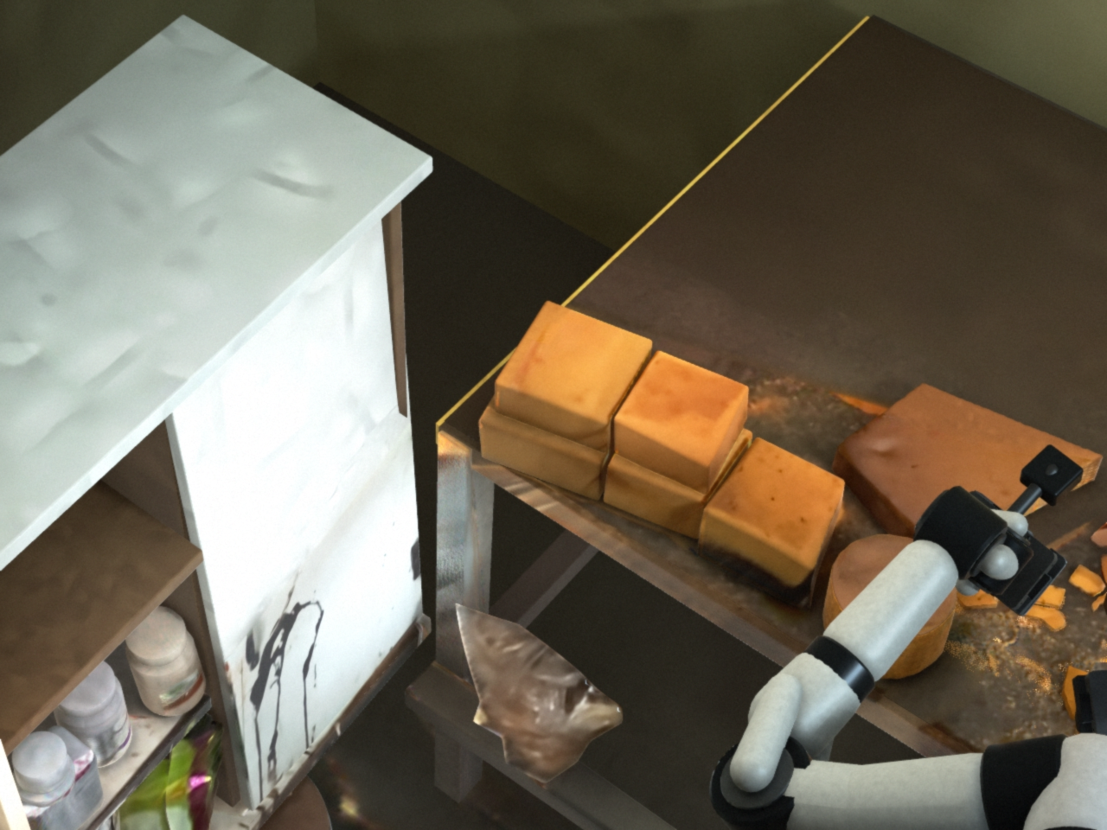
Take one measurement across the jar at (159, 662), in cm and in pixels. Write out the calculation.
True size ≈ 7.0 cm
Opposite edges: (132, 672), (197, 651)
Size in the image = √((197 - 132)² + (672 - 651)²) = 68 px
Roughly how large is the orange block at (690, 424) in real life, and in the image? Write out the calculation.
True size ≈ 12.6 cm
Opposite edges: (629, 394), (733, 445)
Size in the image = √((733 - 629)² + (445 - 394)²) = 116 px
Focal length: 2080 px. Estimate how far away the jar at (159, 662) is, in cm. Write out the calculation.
Distance from the camera = focal length × true size / size in the image = 2080 × 7.0 / 68 = 214.1 cm
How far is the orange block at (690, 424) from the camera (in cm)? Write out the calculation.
Distance from the camera = focal length × true size / size in the image = 2080 × 12.6 / 116 = 225.9 cm
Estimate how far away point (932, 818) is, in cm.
158.2
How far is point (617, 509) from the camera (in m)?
2.29
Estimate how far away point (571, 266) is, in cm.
363.1
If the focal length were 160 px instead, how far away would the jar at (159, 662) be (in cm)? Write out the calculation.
Distance from the camera = focal length × true size / size in the image = 160 × 7.0 / 68 = 16.5 cm
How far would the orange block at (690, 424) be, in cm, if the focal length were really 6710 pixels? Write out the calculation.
Distance from the camera = focal length × true size / size in the image = 6710 × 12.6 / 116 = 728.8 cm
